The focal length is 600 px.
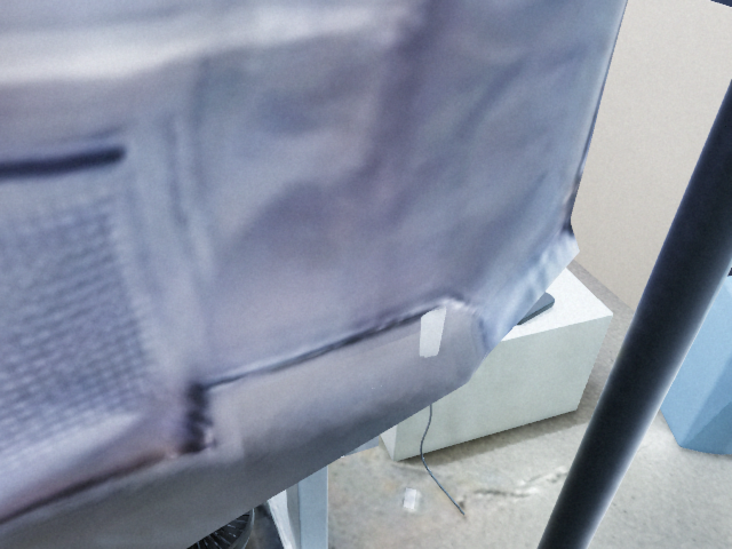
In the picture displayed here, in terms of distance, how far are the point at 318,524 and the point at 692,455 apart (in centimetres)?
90.0

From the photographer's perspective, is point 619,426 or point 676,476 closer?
point 619,426

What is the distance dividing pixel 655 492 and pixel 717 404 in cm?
22.8

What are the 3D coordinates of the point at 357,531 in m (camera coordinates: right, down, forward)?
(-0.017, 0.507, 1.191)

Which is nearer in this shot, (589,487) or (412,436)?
(589,487)

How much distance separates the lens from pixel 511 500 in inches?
49.55

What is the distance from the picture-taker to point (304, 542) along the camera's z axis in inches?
39.76

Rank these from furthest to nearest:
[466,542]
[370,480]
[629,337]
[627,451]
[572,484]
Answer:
1. [370,480]
2. [466,542]
3. [572,484]
4. [627,451]
5. [629,337]

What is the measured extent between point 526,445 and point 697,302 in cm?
125.4

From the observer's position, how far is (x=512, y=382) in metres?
1.293

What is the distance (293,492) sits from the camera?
95.9 centimetres

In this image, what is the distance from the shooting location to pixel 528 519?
4.020 ft

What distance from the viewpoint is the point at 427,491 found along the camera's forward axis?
126.8cm

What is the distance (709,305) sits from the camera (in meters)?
0.206

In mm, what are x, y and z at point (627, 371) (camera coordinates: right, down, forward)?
(100, 37, 231)

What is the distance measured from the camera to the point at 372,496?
1.252 meters

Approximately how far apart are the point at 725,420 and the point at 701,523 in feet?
0.723
